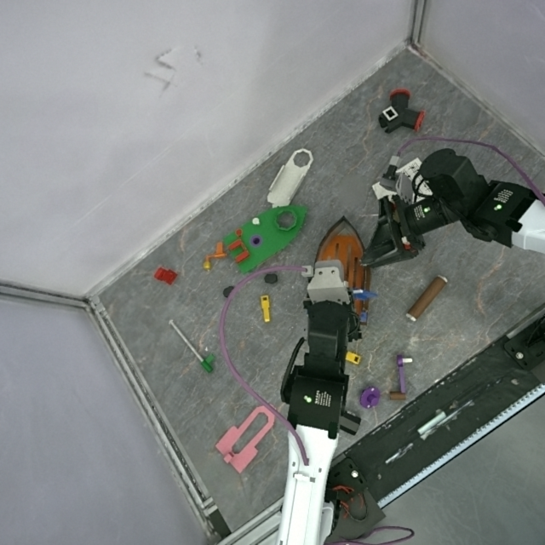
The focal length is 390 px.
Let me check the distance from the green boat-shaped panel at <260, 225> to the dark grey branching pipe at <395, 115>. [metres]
0.426 m
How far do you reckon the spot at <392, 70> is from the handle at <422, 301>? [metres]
0.629 m
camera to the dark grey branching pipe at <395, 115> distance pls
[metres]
0.947 m
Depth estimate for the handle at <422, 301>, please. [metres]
0.876 m
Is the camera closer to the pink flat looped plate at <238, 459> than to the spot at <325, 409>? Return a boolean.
false
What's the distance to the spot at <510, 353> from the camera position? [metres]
0.830 m
